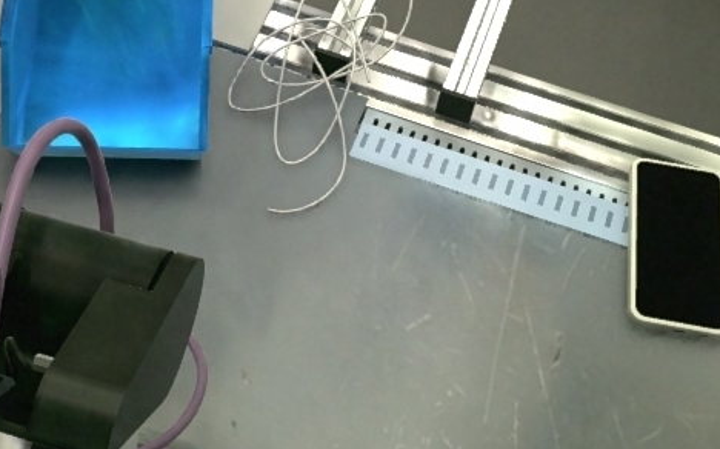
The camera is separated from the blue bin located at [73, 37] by 106.9 cm.
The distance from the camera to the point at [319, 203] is 101.1 cm.
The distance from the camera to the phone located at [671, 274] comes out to 99.9 cm.
